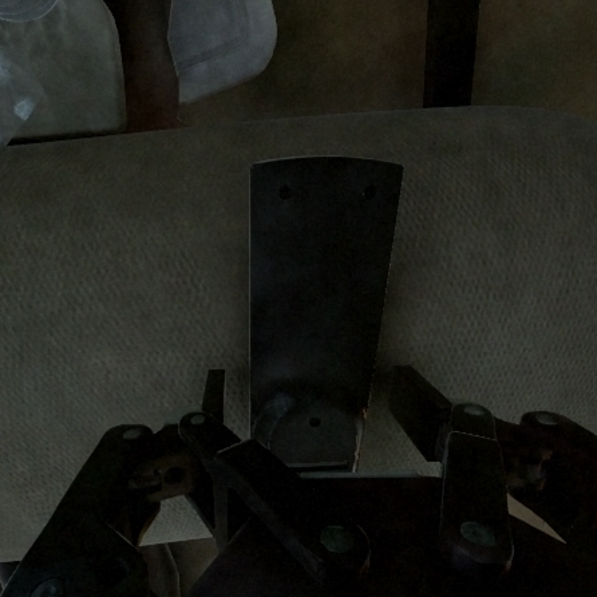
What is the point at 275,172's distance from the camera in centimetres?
12.6

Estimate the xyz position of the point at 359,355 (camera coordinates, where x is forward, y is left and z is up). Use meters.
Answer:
(0.152, -0.022, -0.022)

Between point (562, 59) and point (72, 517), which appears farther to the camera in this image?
point (562, 59)

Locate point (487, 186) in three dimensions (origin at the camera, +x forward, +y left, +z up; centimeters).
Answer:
(18.2, -7.8, 4.6)

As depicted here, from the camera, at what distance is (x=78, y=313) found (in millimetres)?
146

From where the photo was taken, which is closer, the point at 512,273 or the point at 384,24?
the point at 512,273

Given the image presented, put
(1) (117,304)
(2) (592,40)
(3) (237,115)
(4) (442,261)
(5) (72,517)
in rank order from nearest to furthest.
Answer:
1. (5) (72,517)
2. (1) (117,304)
3. (4) (442,261)
4. (3) (237,115)
5. (2) (592,40)

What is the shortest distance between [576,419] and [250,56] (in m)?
0.620

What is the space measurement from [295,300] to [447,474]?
2.86 inches

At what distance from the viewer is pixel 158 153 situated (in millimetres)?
175

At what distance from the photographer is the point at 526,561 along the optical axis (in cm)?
7.4

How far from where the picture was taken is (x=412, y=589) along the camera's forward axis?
6.6 centimetres

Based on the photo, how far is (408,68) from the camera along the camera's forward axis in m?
0.820

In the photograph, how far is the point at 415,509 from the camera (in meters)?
0.085

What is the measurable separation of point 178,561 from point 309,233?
68.7 cm

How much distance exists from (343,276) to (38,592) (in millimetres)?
116

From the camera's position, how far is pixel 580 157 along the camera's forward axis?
0.653ft

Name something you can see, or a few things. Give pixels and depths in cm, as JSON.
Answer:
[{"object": "dark flat bar", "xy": [333, 204], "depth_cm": 13.1}]
